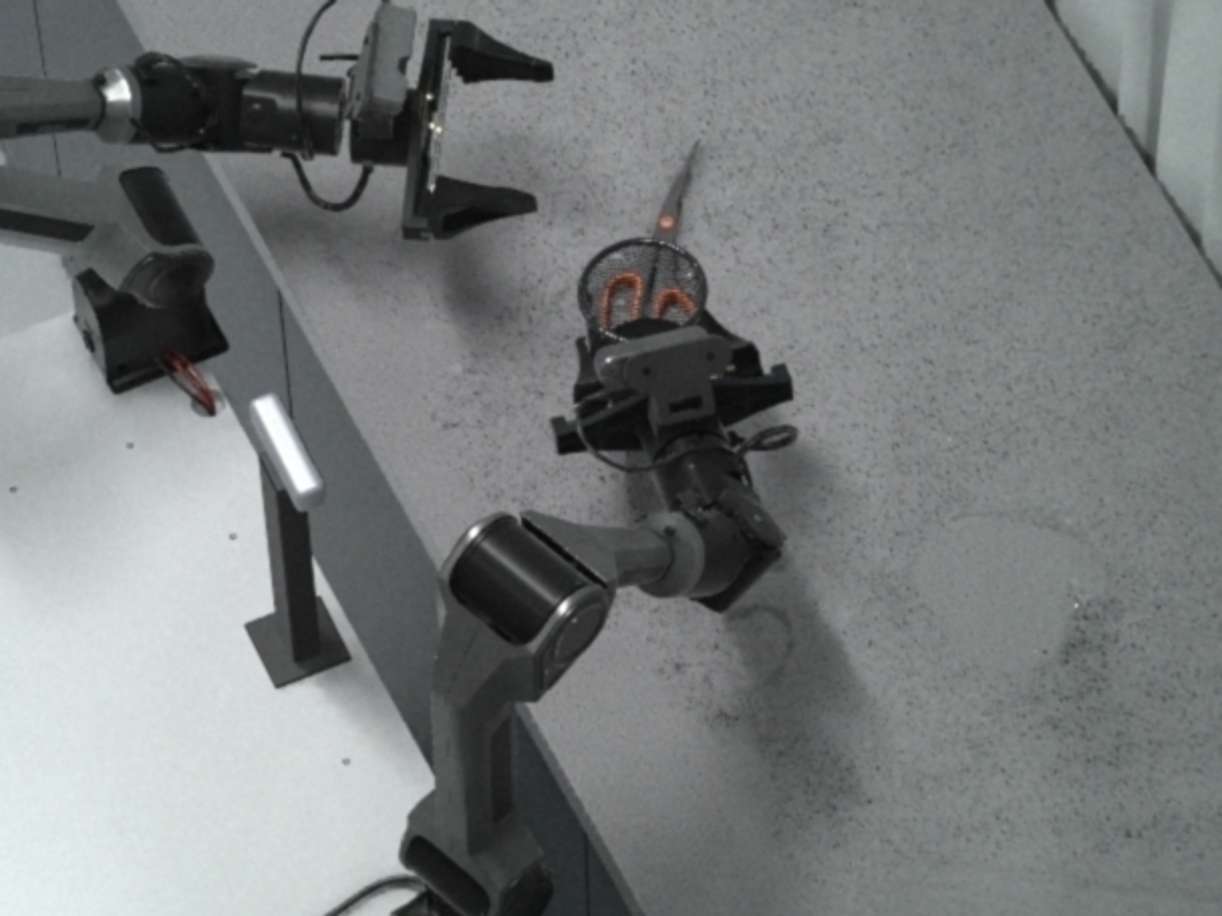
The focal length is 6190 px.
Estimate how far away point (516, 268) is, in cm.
450.9
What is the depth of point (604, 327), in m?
4.387
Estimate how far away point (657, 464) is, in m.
4.222
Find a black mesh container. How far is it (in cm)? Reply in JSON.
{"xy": [635, 331], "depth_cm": 439.9}
